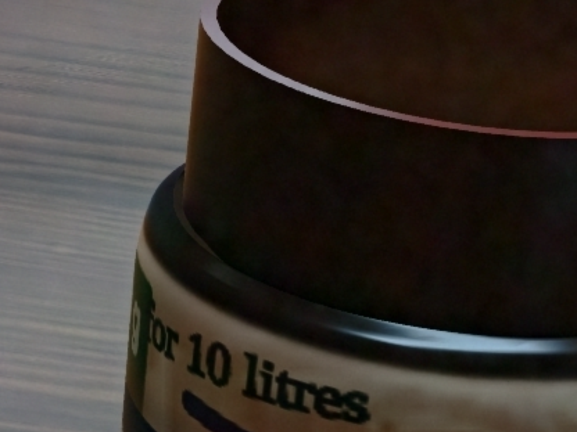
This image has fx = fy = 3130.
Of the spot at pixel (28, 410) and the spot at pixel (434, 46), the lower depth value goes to the spot at pixel (434, 46).
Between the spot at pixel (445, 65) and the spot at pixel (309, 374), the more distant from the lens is the spot at pixel (445, 65).
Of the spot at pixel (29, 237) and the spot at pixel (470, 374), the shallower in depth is the spot at pixel (470, 374).
